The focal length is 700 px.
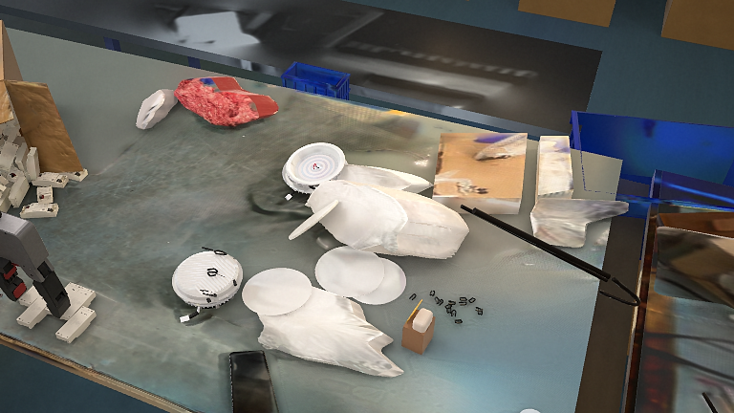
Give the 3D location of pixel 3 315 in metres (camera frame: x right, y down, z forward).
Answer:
(-0.868, 0.261, 1.680)

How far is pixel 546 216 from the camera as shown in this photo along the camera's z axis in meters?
1.94

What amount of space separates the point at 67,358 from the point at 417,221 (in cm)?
88.6

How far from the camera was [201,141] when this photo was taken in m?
2.21

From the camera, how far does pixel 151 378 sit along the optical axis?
1.56 meters

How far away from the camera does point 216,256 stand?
68.88 inches

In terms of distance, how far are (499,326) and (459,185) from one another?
0.46 m

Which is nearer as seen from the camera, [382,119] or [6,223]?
[6,223]

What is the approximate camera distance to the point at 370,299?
5.701 feet

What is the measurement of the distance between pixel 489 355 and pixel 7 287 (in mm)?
1131

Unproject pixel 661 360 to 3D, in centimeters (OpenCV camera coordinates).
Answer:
(68.2, 35.7, 162.7)

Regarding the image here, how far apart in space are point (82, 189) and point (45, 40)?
952 mm

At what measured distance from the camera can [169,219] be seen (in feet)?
6.38

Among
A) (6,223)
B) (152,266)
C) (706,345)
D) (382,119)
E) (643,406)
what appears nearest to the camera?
(6,223)

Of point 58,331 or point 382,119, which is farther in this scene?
point 382,119

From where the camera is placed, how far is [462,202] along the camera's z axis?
1956 millimetres

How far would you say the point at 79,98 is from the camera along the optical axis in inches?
93.63
